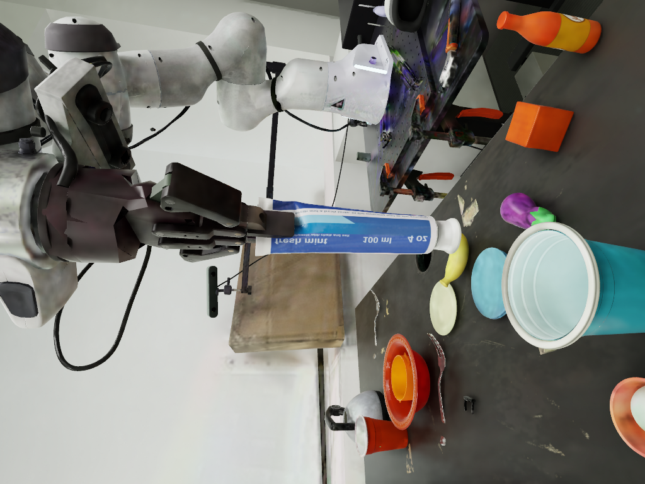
distance from camera to the red bowl at pixel (421, 380): 0.719 meters
more distant of the red cup at pixel (387, 432) / the teal cup at pixel (603, 280): The red cup
est. distance the red cup at pixel (387, 432) to the bar clamp at pixel (428, 195): 0.541 meters
the bar clamp at pixel (428, 195) distance from viewpoint: 0.962 meters
